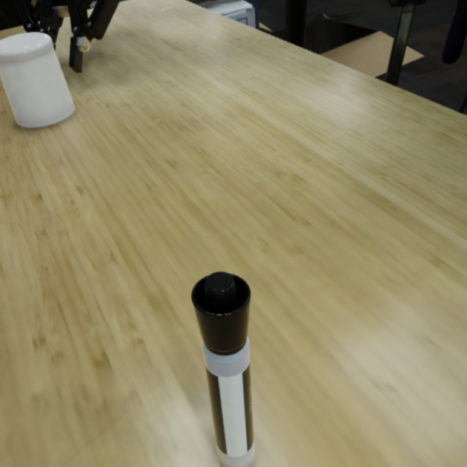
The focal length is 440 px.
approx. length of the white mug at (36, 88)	104 mm
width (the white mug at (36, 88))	66 mm
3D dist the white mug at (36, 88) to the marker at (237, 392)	447 mm
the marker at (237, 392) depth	163 mm
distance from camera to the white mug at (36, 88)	487 mm
